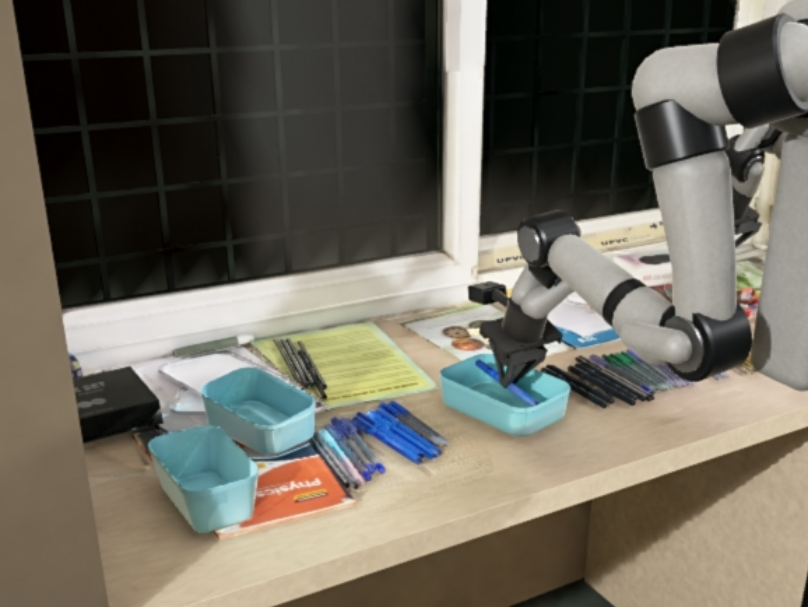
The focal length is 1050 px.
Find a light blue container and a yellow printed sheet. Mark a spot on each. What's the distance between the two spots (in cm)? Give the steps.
Light blue container: at (203, 458), depth ~ 130.1 cm
Yellow printed sheet: at (368, 375), depth ~ 160.0 cm
Difference in the image plane ~ 19.6 cm
Depth difference = 160.0 - 130.1 = 29.9 cm
Distance = sqrt(difference in the image plane**2 + depth difference**2) = sqrt(19.6**2 + 29.9**2) = 35.8 cm
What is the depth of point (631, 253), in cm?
204.5
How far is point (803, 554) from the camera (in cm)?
180.5
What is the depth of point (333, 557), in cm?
117.5
